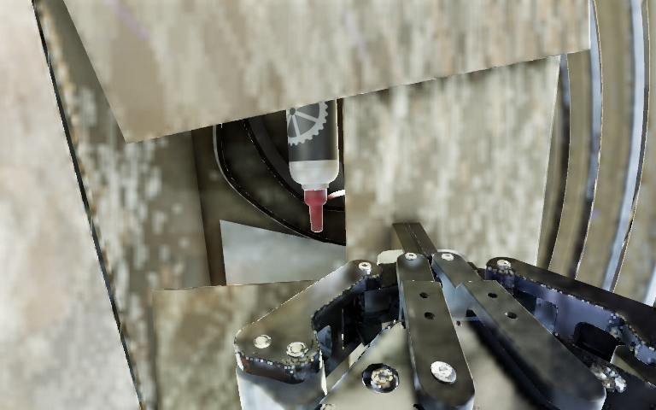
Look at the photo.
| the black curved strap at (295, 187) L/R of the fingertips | left |
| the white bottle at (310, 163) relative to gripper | 54 mm left / 24 mm up / 79 mm forward |
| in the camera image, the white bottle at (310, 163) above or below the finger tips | above |
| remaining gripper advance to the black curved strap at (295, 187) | 97 mm |
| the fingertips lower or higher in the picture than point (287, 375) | higher |
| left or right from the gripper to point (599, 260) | right |
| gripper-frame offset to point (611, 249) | 127 mm right / 15 mm down / 22 mm forward |
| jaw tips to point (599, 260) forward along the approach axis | 26 mm |
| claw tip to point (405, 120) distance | 61 mm |
